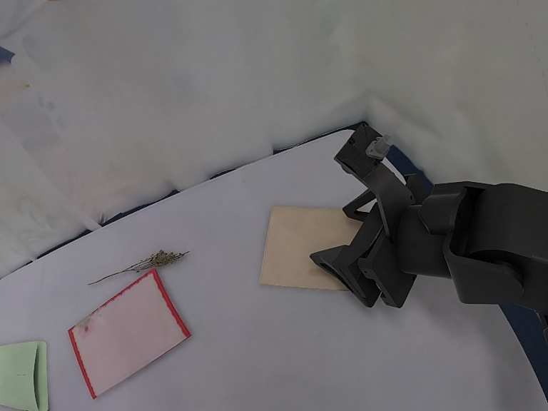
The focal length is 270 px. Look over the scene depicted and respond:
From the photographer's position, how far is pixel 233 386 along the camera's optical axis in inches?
8.93

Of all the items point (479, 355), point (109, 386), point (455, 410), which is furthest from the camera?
point (109, 386)

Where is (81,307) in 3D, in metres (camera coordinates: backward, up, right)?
(-0.291, -0.145, -0.273)

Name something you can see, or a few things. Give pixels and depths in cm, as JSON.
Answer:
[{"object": "pink red-bordered letter paper", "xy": [138, 343], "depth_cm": 25.6}, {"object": "dried flower sprig", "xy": [166, 257], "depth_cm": 31.7}]

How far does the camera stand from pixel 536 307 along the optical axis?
0.107 metres

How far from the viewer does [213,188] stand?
384 millimetres

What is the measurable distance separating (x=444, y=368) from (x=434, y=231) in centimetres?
17.5

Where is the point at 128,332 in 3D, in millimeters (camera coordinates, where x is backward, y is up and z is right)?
(-265, -154, -177)

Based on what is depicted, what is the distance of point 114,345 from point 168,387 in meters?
0.089

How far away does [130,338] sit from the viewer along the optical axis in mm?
260

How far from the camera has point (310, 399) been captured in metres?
0.211

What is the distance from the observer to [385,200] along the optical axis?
0.579ft

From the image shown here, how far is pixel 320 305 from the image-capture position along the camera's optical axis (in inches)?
10.56

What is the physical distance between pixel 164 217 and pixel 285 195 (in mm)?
177

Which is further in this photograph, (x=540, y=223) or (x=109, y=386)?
(x=109, y=386)

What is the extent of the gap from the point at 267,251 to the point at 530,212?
26.5 centimetres

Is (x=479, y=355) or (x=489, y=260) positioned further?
(x=479, y=355)

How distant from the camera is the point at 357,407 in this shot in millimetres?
199
